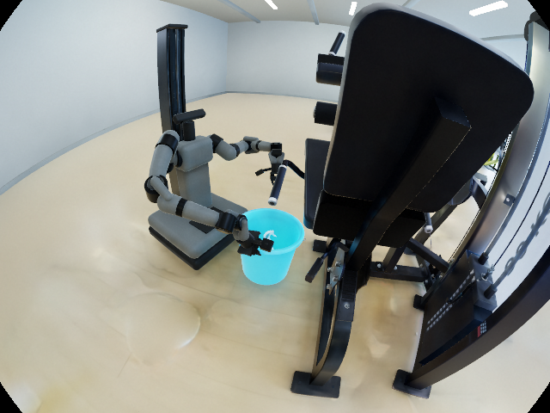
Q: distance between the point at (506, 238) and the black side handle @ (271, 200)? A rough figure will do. Roughly 37 inches.
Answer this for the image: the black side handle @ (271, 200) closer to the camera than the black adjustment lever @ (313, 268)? No.
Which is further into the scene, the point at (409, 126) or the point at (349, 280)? The point at (349, 280).
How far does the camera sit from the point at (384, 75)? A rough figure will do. Roughly 9 inches.
